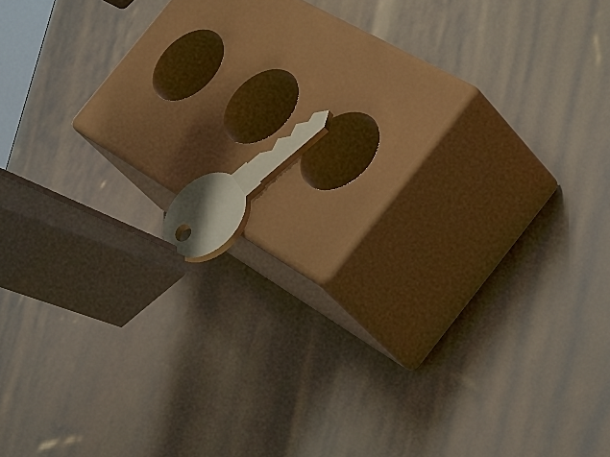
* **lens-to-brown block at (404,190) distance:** 50.1 centimeters
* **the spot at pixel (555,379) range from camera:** 50.3 centimeters
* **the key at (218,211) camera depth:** 52.3 centimeters
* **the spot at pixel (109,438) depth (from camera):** 56.4 centimeters
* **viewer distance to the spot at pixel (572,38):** 55.2 centimeters
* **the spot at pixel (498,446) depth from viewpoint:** 50.2 centimeters
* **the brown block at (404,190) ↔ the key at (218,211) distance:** 4.5 centimeters
